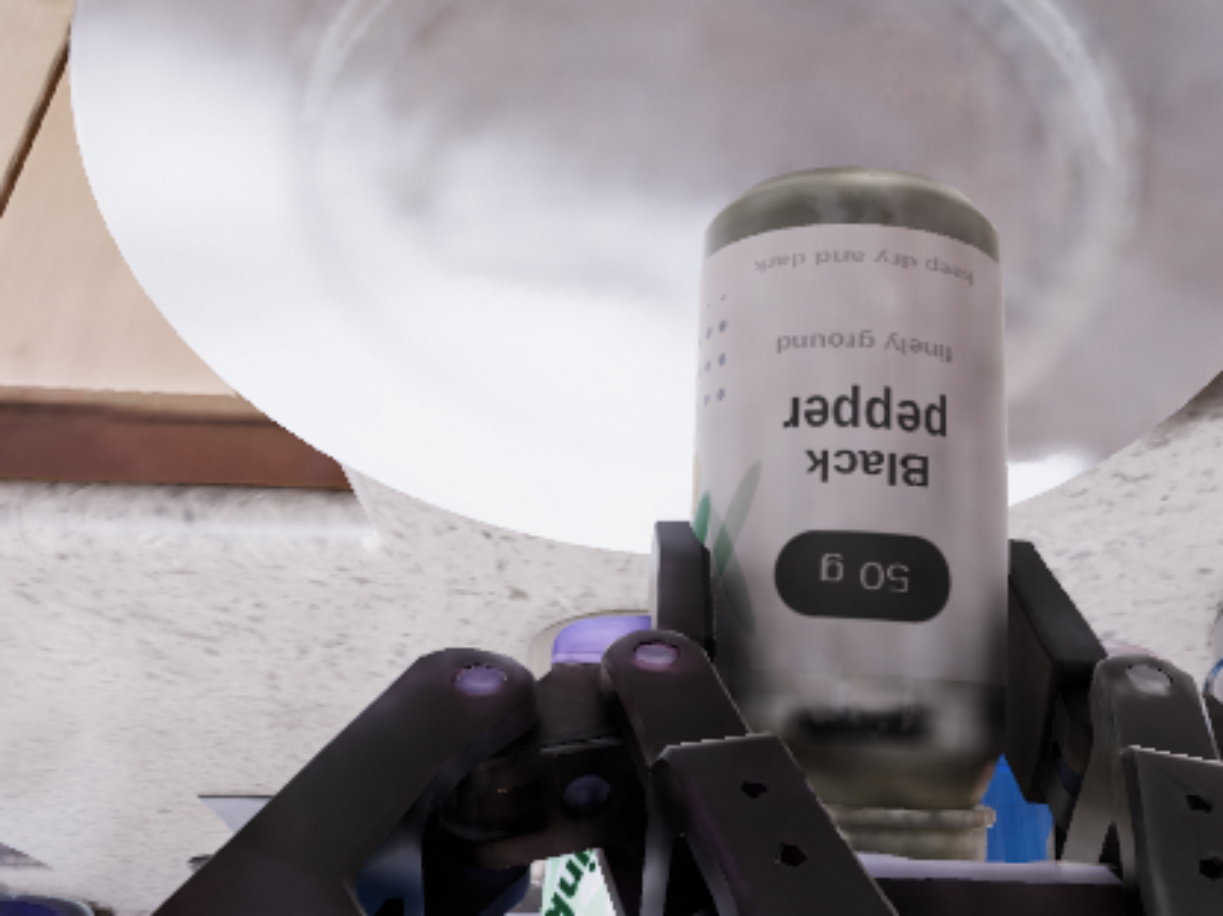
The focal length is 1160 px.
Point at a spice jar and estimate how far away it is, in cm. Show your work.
Pixel: (829, 301)
Edges: (848, 164), (848, 806)
Span in pixels = 806 - 164 = 642 px
Physical span ≈ 8.4 cm
Depth = focal length * physical span / span in pixels = 1160 * 8.4 / 642 = 15.2 cm
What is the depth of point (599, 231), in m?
0.234
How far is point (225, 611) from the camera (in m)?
0.411
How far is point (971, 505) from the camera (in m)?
0.152
